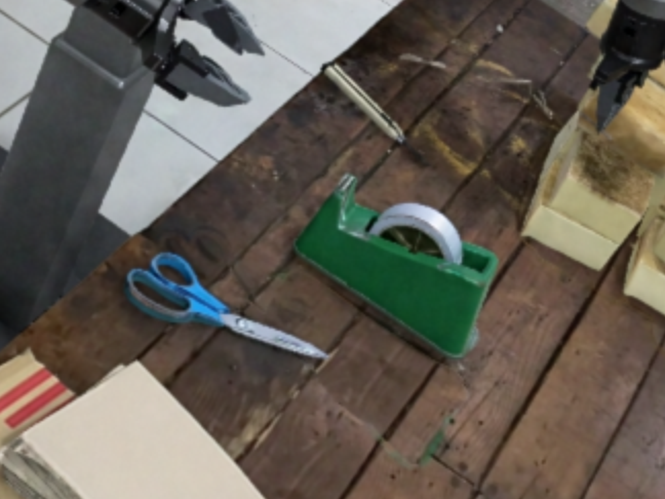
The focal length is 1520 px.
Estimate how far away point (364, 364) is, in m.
1.521
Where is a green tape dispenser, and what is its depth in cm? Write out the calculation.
Location: (376, 267)
Edge pixels: (320, 205), (479, 311)
Size in pixels = √((479 − 320)² + (311 − 205)²) = 191 px
Real size ≈ 19.4 cm
Distance = focal length × real size / size in pixels = 1520 × 19.4 / 191 = 154.4 cm
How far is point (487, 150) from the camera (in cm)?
187.5
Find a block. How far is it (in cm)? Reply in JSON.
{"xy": [546, 231], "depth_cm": 176.5}
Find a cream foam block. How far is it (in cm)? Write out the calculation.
Location: (598, 189)
Edge pixels: (560, 165), (645, 211)
Size in pixels = √((645 − 560)² + (211 − 165)²) = 97 px
Real size ≈ 11.6 cm
Distance = focal length × real size / size in pixels = 1520 × 11.6 / 97 = 181.8 cm
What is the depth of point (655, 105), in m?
1.820
